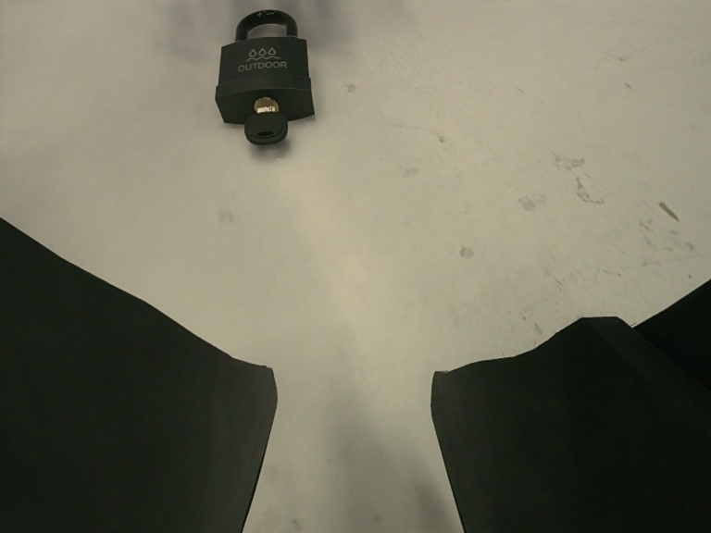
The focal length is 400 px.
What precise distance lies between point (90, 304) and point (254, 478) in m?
0.068

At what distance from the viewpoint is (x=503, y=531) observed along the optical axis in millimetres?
61

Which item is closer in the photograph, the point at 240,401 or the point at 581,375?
the point at 581,375

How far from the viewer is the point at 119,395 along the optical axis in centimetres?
4.2

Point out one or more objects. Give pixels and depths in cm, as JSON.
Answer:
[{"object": "black padlock", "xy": [273, 81], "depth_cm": 22.7}, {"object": "key", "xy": [268, 121], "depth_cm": 22.6}]

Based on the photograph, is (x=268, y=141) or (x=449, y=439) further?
(x=268, y=141)

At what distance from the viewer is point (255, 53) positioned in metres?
0.241

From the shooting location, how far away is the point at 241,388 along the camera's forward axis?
7.8 centimetres

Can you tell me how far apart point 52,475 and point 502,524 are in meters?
0.060

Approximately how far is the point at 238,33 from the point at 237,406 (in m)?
0.267

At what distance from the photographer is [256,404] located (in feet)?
0.296

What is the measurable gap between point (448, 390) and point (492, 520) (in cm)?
2.8

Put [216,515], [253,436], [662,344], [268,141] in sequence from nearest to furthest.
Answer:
[662,344] → [216,515] → [253,436] → [268,141]

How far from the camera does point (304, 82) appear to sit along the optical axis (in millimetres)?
230

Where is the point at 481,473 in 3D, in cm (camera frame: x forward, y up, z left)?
(6.9, -3.6, -2.2)

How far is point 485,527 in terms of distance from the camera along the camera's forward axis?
0.068m

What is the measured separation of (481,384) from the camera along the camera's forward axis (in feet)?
0.223

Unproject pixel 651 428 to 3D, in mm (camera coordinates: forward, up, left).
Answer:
(32, -13, -24)
